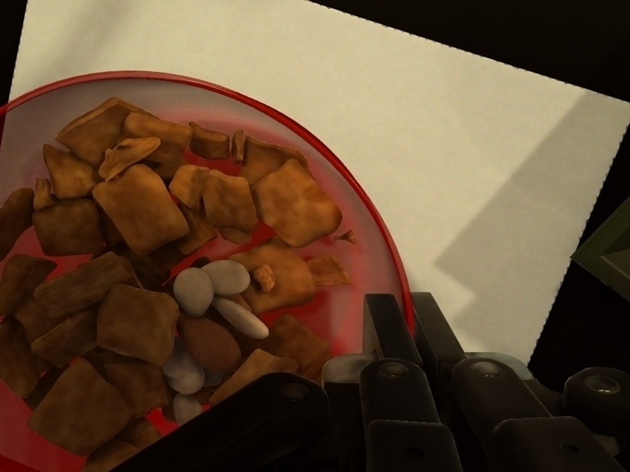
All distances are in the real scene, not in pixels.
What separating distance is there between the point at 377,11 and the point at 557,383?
0.395 feet

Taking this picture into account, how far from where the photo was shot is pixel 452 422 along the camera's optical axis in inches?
5.01

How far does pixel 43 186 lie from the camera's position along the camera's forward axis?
0.181m

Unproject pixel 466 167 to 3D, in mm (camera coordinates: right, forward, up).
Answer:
(42, 196, 19)

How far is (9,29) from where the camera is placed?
20.4cm

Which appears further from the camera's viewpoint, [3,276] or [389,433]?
[3,276]

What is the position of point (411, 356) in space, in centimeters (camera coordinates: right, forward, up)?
(1.8, 13.7, -2.3)

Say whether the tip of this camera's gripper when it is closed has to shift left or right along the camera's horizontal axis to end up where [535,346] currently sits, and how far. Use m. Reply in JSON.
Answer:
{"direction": "right", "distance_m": 0.045}

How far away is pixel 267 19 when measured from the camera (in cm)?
19.2

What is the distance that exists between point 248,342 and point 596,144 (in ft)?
0.361

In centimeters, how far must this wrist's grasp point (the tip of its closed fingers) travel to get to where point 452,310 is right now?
4.2

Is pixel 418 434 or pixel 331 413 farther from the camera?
pixel 331 413

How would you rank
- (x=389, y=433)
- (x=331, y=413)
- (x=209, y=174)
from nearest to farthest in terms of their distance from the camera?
(x=389, y=433), (x=331, y=413), (x=209, y=174)

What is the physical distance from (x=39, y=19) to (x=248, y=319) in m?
0.102

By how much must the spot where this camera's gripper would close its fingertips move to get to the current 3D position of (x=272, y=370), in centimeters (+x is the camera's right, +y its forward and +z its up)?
(-3.0, 1.1, -1.2)

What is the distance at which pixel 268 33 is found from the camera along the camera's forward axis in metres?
0.193

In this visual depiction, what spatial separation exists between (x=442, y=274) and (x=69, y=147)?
106mm

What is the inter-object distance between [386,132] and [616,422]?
0.344ft

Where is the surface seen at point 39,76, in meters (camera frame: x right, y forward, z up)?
(-0.078, 0.201, 0.045)

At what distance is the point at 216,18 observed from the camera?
0.192 m

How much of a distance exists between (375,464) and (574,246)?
0.415 ft

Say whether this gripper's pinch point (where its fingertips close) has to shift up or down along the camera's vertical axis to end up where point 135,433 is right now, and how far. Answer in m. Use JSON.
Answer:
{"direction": "down", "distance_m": 0.032}

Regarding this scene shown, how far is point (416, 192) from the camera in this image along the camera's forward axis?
0.653 ft

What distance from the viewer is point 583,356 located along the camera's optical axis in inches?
8.26

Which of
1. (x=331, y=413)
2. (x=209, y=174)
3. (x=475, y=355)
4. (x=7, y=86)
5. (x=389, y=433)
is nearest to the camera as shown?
(x=389, y=433)

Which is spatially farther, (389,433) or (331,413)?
(331,413)

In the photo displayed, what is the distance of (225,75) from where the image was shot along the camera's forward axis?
0.643ft
